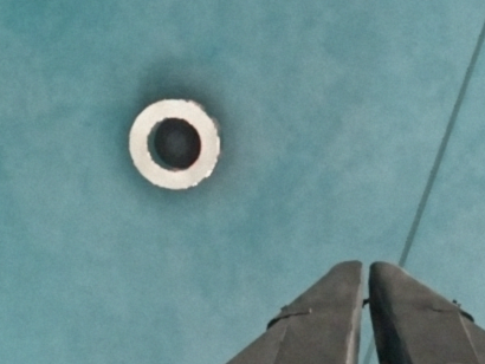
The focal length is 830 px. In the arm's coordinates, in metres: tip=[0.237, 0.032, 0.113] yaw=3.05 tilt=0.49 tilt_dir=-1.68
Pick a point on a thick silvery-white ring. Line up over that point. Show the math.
Thick silvery-white ring: pixel (147, 150)
Where the gripper would land: (353, 204)
Gap right in the picture ≈ -0.058 m
Gap up in the picture ≈ 0.018 m
Picture right, in the arm's axes = (cos(yaw), sin(yaw)) = (cos(3.05), sin(3.05)) = (-0.996, 0.091)
Picture up, in the arm's axes = (-sin(yaw), cos(yaw)) = (-0.091, -0.996)
Move = gap right × picture right + gap up × picture up = -0.058 × (-0.996, 0.091) + 0.018 × (-0.091, -0.996) = (0.056, -0.023) m
Goal = tip + move = (0.237, 0.032) + (0.056, -0.023) = (0.293, 0.009) m
Distance to move = √(0.056² + (-0.023)²) = 0.061 m
Lined up before the move (within 0.02 m)? 0.061 ≥ 0.02, so no
